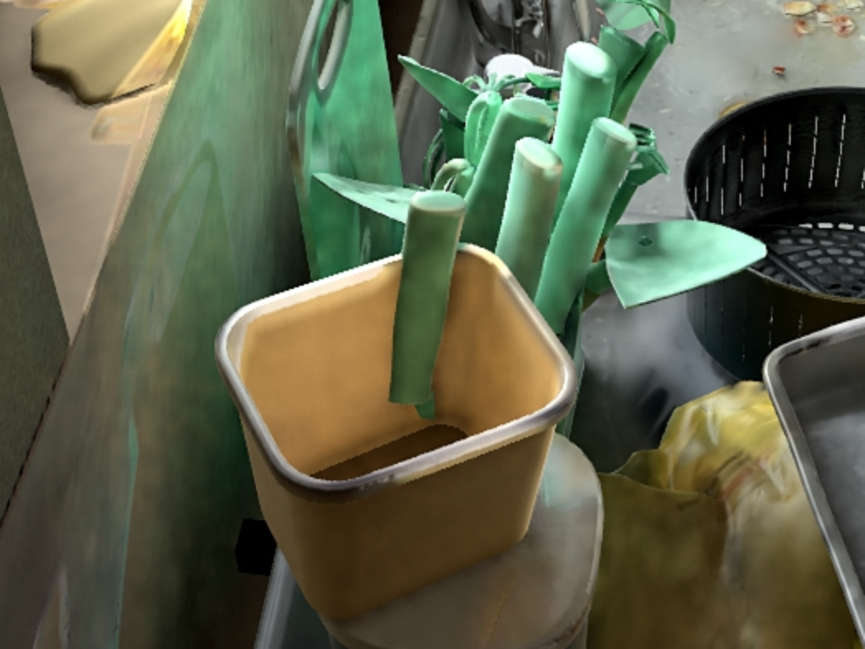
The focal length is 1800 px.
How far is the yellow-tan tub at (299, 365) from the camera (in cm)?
79.3
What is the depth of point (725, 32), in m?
1.57
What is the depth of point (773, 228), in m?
1.25
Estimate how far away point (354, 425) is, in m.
0.87
